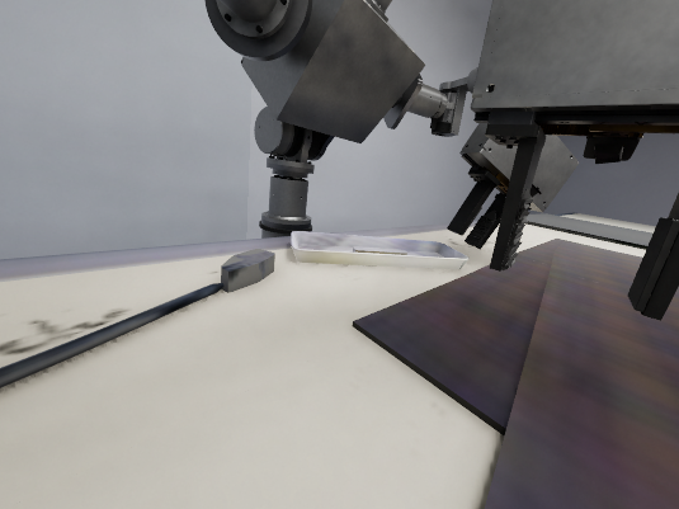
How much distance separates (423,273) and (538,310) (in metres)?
0.119

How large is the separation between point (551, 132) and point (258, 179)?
51.89 inches

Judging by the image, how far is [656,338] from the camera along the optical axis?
0.205 metres

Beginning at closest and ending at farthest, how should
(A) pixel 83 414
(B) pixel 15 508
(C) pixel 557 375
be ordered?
(B) pixel 15 508, (A) pixel 83 414, (C) pixel 557 375

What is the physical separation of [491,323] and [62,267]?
0.344 m

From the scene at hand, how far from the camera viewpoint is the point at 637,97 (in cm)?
10.1

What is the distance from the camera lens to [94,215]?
3.344 ft

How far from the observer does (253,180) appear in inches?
52.01

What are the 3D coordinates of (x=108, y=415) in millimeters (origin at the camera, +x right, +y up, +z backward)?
(-89, -63, -122)

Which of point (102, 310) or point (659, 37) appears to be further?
point (102, 310)

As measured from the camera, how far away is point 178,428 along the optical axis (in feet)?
0.386

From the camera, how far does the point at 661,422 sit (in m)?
0.125

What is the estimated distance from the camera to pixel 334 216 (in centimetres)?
171.9

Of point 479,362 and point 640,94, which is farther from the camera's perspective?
point 479,362

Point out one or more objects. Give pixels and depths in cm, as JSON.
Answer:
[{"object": "dark power cord", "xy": [251, 268], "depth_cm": 23.7}, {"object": "shallow rectangular tray", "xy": [330, 248], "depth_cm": 36.3}]

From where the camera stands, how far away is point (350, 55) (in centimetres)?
48.1

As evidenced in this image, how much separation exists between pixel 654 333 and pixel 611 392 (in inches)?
5.62

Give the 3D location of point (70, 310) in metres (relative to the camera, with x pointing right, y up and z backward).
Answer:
(-0.160, -0.033, -0.187)
